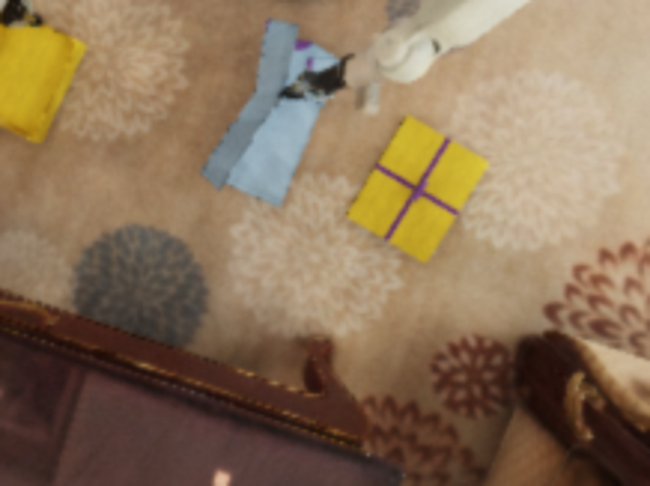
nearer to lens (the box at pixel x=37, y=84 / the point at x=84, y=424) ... point at x=84, y=424
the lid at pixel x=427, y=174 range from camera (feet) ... 3.9
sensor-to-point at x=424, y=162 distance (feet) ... 3.8
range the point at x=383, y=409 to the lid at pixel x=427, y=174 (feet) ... 2.1
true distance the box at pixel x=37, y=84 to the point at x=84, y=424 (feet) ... 2.8
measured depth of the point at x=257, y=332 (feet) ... 4.0
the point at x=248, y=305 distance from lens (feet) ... 4.0
